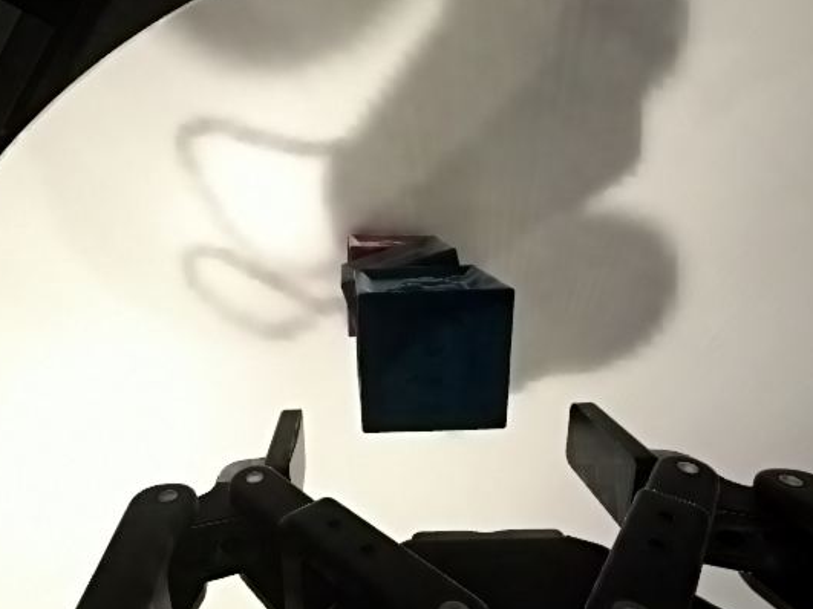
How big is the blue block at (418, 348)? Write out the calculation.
True span: about 5.5 cm
Edges: (356, 350), (511, 346)
Span in the image = sqrt((511 - 356)^2 + (350 - 346)^2) = 155 px
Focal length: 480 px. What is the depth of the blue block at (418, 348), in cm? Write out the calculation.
Distance from the camera = focal length * true span / span in the image = 480 * 5.5 / 155 = 17.0 cm
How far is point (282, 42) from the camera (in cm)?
28.6
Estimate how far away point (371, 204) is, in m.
0.31
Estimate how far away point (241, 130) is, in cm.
30.1
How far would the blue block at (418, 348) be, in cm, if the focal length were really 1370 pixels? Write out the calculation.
Distance from the camera = focal length * true span / span in the image = 1370 * 5.5 / 155 = 48.6 cm
